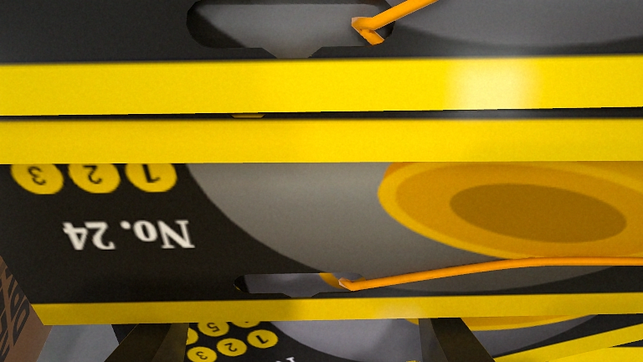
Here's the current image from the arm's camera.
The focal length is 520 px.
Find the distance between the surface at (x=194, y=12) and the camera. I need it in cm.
7
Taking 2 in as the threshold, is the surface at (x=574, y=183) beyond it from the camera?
Yes.
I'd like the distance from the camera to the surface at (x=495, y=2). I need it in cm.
7
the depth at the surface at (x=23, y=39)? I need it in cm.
7
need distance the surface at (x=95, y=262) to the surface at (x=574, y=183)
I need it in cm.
9
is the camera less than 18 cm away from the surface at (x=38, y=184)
Yes.
